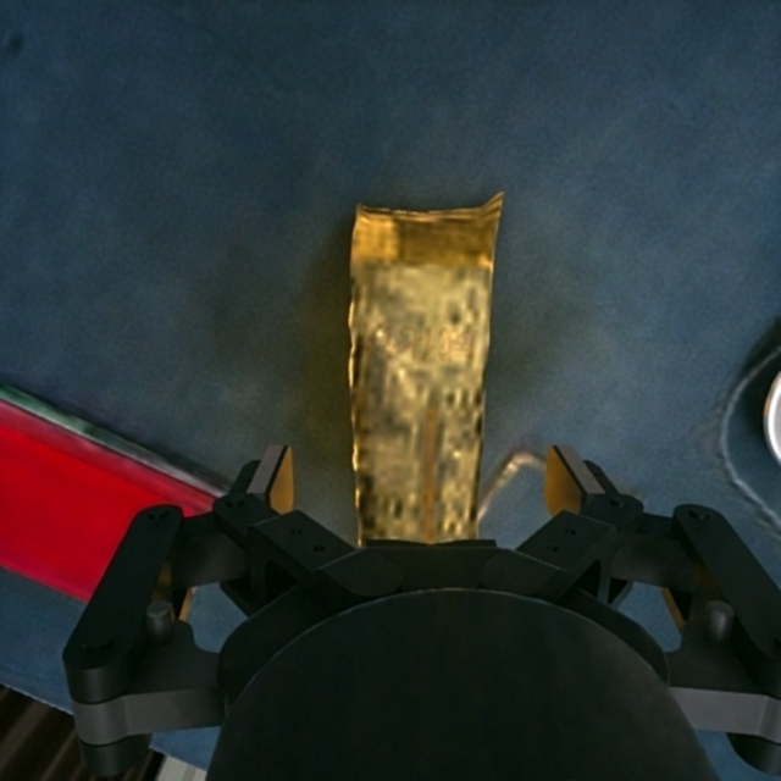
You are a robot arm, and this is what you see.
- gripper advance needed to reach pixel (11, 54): 2 in
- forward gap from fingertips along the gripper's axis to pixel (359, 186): 2 in
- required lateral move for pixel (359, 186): left
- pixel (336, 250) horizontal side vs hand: left
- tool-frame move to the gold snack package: 0 in to the left, 1 in up and 0 in forward
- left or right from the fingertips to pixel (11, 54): left
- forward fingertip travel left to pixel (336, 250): 2 in
